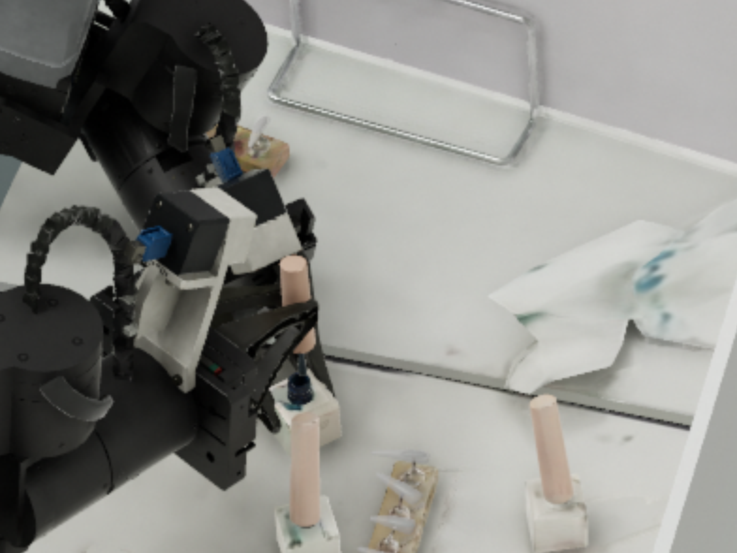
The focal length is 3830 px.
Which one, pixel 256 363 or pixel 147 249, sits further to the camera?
pixel 256 363

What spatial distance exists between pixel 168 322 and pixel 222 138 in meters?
0.129

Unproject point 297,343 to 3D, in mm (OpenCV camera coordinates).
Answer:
(-35, 33, 1915)

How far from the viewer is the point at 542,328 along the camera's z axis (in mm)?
1998

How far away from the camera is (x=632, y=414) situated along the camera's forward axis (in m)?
2.006

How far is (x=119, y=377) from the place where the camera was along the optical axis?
1830 mm

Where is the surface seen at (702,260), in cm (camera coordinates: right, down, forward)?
(17.7, -0.8, 203.3)

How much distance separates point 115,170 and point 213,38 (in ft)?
0.392

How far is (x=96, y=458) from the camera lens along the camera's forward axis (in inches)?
71.31

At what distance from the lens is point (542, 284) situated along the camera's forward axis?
2005 mm

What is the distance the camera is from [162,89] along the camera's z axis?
1969 mm

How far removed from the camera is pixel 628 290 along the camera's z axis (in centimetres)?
202.1

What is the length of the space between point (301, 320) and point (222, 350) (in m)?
0.073

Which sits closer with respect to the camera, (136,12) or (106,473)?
(106,473)

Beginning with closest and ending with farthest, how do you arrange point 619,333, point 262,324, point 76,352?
point 76,352 < point 262,324 < point 619,333

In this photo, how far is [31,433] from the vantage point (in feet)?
5.783

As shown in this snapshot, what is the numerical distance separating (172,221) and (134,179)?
0.211m
